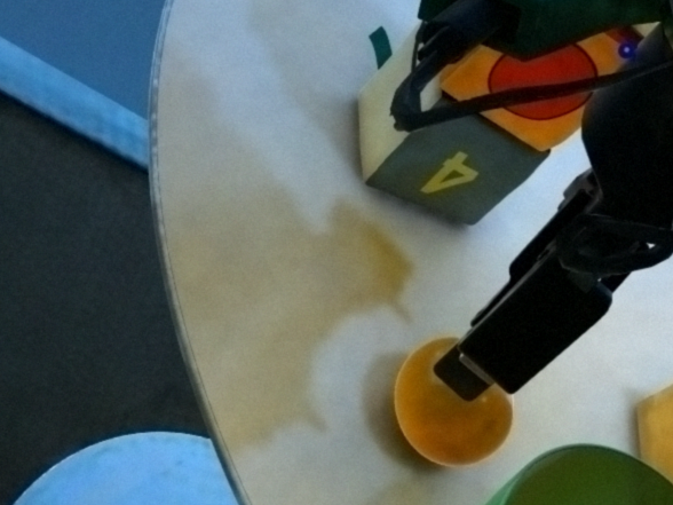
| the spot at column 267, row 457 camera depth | 46.6 cm |
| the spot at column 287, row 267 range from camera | 52.9 cm |
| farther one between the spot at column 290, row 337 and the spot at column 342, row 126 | the spot at column 342, row 126 |
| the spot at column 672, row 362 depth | 66.0 cm |
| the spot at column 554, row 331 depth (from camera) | 35.3 cm |
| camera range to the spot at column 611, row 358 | 62.9 cm |
